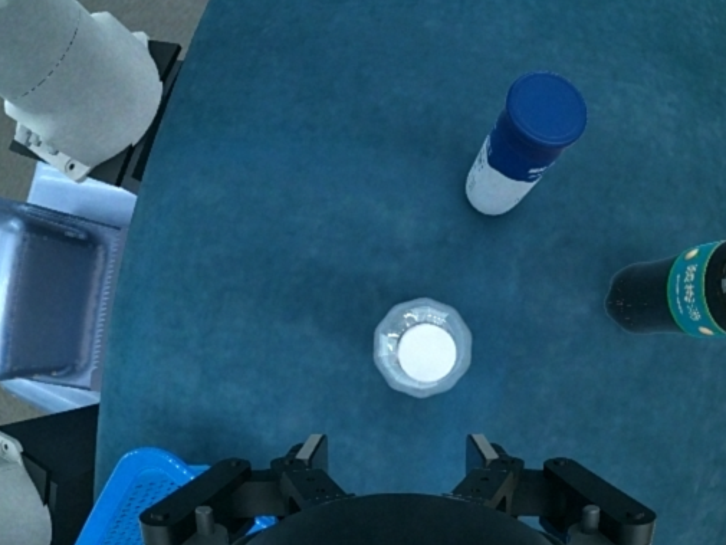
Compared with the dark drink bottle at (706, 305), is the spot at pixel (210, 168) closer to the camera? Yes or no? no
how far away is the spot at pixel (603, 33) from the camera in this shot about 0.405 metres
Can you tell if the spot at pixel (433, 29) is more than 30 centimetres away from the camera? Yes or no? yes
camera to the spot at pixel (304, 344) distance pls about 0.397 metres
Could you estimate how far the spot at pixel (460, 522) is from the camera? about 0.061 metres
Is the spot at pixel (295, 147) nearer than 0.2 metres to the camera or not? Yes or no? no
